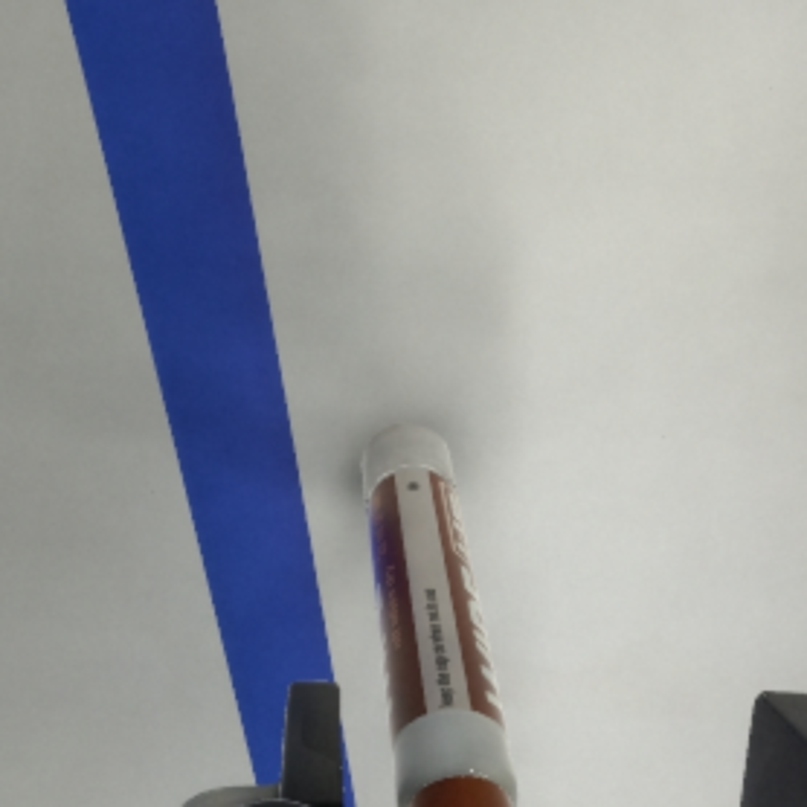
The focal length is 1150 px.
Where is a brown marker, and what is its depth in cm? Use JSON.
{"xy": [457, 712], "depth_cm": 16.3}
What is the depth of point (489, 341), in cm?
22.0
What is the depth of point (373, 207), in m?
0.204
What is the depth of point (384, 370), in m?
0.223
